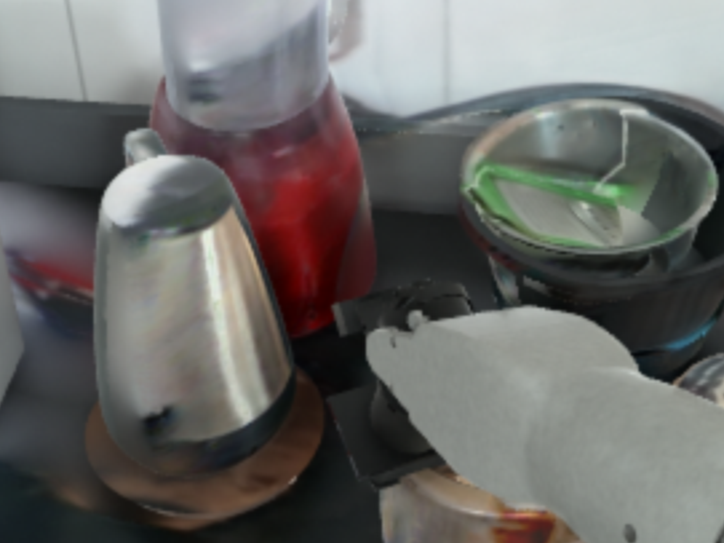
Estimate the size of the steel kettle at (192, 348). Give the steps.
Actual size ≈ 27.3 cm
Edges: (168, 155), (208, 475)
Size in the image = √((208 - 168)² + (475 - 155)²) = 322 px
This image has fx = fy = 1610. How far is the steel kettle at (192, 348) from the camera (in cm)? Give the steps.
Distance from the camera = focal length × actual size / size in the image = 1610 × 27.3 / 322 = 136.5 cm
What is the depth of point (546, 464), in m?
0.88
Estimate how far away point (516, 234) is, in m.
1.40
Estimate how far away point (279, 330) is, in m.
1.36
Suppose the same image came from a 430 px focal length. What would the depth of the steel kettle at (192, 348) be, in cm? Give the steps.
Distance from the camera = focal length × actual size / size in the image = 430 × 27.3 / 322 = 36.5 cm
